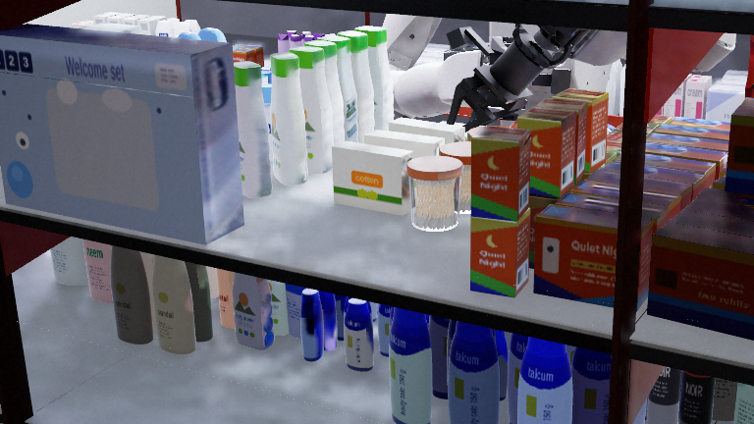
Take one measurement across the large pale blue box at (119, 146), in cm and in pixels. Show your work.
Physical size ≈ 23.7 cm
Edge pixels: (112, 225), (131, 33)
Size in the image = √((131 - 112)² + (225 - 33)²) = 193 px
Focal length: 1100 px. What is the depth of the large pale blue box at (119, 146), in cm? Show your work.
Depth = focal length × physical size / size in the image = 1100 × 23.7 / 193 = 135.1 cm
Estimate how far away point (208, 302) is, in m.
1.777
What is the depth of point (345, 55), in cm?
157.0
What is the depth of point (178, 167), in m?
1.282
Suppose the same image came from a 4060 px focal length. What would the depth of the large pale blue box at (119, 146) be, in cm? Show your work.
Depth = focal length × physical size / size in the image = 4060 × 23.7 / 193 = 498.6 cm
